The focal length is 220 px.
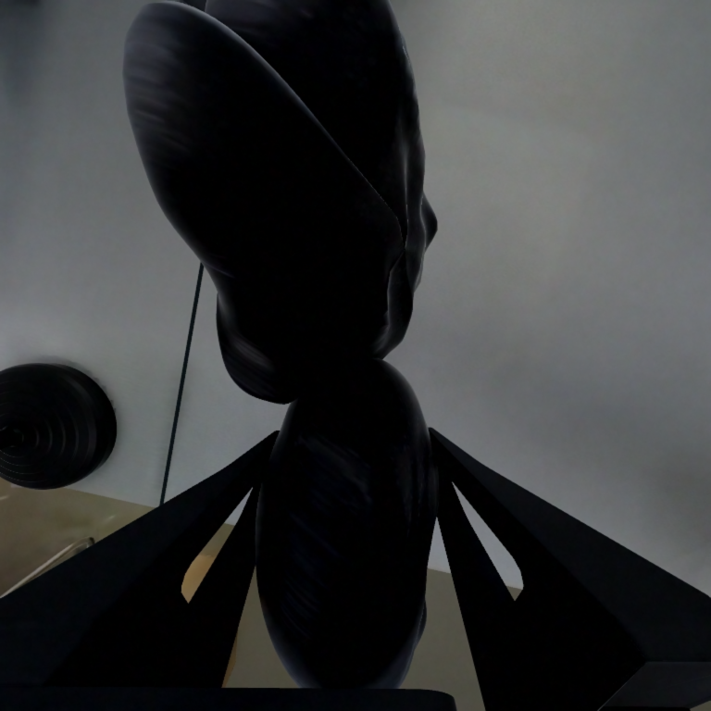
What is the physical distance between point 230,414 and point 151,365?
0.272 feet

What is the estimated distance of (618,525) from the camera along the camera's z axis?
0.705 feet

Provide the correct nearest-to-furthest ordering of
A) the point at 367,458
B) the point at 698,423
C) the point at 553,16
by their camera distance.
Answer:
1. the point at 367,458
2. the point at 553,16
3. the point at 698,423

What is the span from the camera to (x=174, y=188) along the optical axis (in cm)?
4.6

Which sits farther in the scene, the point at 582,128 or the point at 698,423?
the point at 698,423

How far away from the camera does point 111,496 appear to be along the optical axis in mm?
213

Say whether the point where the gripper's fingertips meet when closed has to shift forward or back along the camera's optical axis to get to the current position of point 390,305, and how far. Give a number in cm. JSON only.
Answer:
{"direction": "back", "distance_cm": 2.6}

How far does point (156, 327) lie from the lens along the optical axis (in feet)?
0.649

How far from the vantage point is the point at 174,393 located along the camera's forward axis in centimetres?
20.3

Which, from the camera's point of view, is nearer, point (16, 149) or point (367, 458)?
point (367, 458)

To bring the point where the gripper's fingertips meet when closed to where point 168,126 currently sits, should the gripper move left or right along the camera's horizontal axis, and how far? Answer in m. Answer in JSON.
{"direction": "left", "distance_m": 0.033}

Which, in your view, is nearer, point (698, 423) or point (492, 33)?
point (492, 33)

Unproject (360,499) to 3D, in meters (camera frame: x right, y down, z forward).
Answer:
(0.001, 0.040, 0.063)

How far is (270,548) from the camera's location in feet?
0.208

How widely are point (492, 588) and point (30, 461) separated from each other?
0.331 meters

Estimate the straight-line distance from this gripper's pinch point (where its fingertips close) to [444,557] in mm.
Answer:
211

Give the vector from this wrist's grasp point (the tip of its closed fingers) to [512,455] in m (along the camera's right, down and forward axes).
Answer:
(0.148, 0.052, 0.099)

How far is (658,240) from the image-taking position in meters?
0.190

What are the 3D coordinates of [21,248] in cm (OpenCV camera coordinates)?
(-28.7, -9.2, 19.2)

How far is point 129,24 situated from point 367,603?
0.389 metres

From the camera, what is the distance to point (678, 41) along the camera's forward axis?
0.576 ft

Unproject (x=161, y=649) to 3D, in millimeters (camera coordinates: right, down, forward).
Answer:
(-38, 58, 44)

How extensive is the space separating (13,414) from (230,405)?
0.530ft

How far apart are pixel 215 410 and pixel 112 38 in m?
0.309

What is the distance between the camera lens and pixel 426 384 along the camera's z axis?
0.663ft

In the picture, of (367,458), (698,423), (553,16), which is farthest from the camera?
(698,423)

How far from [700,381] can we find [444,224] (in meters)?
0.272
